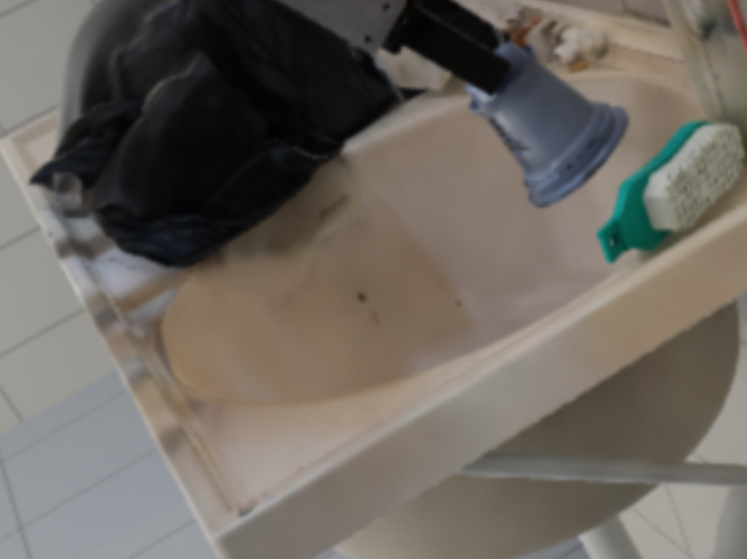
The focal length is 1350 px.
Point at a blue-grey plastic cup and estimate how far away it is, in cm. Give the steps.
Location: (562, 159)
Edges: (496, 88), (597, 172)
Apparent size = √((597 − 496)² + (172 − 88)²) = 131 px
Real size ≈ 9.8 cm
Distance from the camera = focal length × real size / apparent size = 1350 × 9.8 / 131 = 101.0 cm
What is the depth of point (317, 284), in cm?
125.0
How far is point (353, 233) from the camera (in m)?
1.27
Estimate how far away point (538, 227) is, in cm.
127.5
